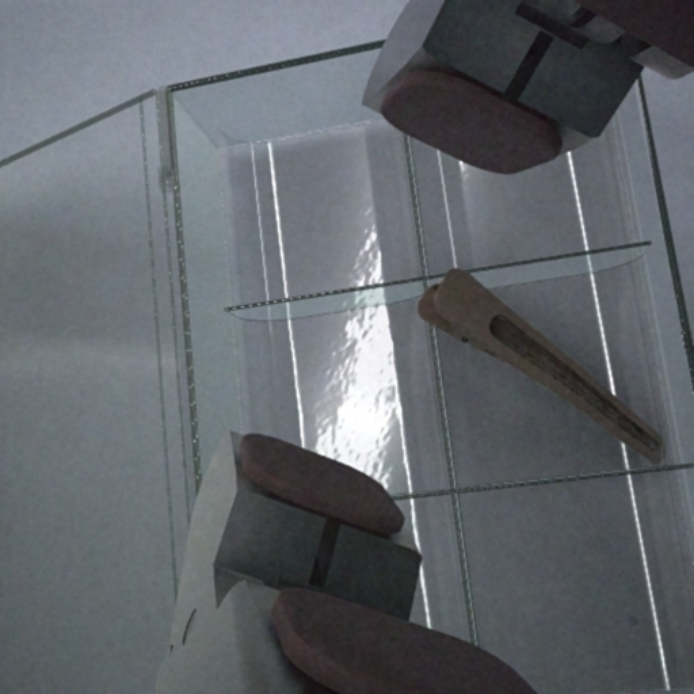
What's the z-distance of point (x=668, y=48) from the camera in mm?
90
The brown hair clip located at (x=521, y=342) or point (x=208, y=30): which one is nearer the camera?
brown hair clip located at (x=521, y=342)
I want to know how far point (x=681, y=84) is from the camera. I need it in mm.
234
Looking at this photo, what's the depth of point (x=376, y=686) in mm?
70
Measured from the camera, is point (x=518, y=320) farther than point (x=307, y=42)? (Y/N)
N.
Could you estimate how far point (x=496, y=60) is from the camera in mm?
122
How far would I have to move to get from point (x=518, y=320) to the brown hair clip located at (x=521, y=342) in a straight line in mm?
7
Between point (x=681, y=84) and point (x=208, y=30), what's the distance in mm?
153
